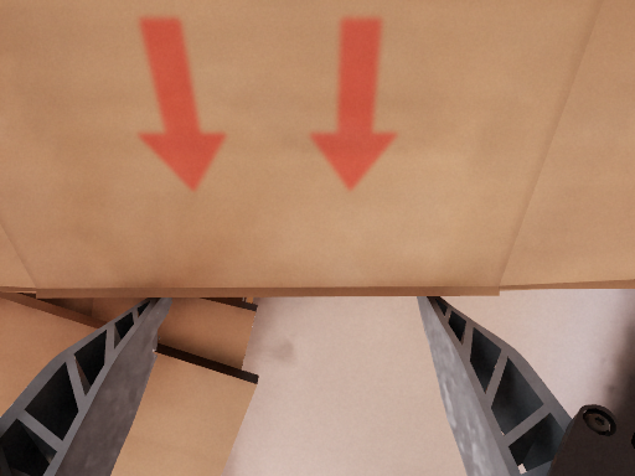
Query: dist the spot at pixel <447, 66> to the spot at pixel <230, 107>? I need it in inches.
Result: 1.9
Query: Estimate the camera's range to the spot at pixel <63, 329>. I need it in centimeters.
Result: 16.3
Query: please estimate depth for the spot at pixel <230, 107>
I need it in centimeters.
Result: 9.9
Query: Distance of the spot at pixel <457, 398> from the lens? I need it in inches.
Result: 4.5
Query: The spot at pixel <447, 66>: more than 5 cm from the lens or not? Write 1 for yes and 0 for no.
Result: 1
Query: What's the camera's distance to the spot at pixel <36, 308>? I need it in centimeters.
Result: 16.1
